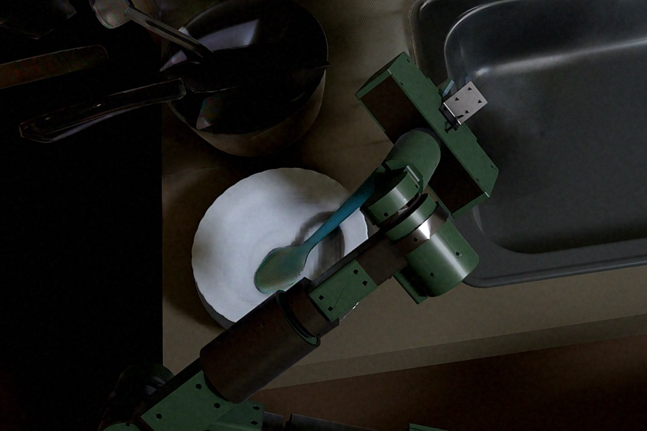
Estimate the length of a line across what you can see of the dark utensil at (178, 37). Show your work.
Actual size ≈ 11.8 cm
Opposite edges: (126, 9), (209, 55)
Size in pixels = sqrt((209 - 126)^2 + (55 - 9)^2) = 95 px
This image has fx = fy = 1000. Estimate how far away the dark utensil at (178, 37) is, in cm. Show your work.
Depth = focal length * actual size / size in pixels = 1000 * 11.8 / 95 = 124.2 cm
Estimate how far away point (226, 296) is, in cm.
112.3
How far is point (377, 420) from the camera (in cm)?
137.8
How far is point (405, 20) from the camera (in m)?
1.33
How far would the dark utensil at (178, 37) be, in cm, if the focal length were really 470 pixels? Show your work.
Depth = focal length * actual size / size in pixels = 470 * 11.8 / 95 = 58.4 cm
